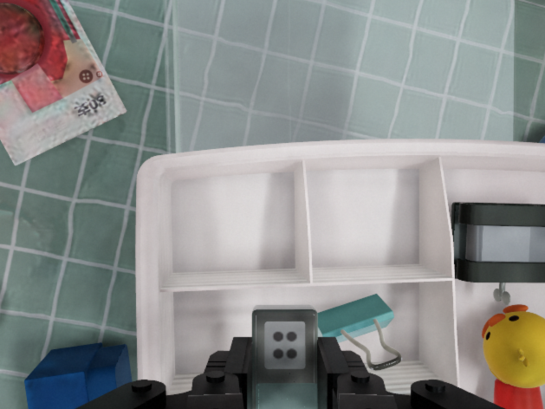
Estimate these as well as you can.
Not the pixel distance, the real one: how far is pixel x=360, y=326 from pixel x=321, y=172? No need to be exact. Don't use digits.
Three inches.
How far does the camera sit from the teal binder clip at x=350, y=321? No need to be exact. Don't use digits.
Nine inches.
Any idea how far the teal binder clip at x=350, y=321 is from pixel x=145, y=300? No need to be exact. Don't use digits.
Three inches.
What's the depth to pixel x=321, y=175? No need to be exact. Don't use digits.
Ten inches.
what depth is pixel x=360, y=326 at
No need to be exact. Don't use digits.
Nine inches.
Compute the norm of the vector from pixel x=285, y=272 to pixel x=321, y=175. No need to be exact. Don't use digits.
Two inches.
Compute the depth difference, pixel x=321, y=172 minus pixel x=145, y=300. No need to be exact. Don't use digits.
Two inches.
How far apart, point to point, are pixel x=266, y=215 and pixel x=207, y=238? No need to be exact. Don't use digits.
One inch.
